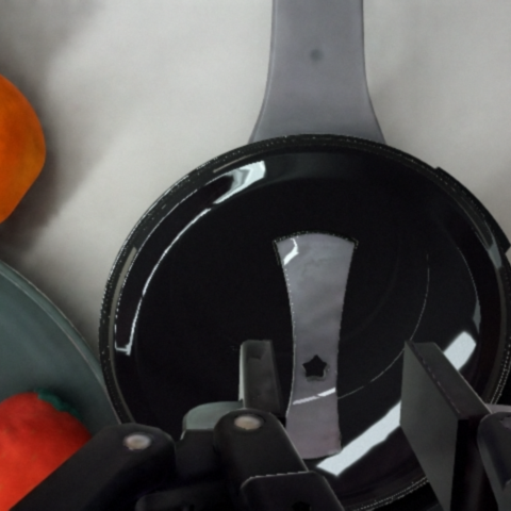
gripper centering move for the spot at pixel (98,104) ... left 2.8 inches; up 2.1 inches
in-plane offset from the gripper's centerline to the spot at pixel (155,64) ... left 1.9 inches; up 2.7 inches
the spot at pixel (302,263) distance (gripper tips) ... 1.2 inches
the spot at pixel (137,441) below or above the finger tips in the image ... below
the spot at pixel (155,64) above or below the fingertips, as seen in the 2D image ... above
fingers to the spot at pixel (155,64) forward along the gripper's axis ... 4.7 inches
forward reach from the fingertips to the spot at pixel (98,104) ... 4.7 inches
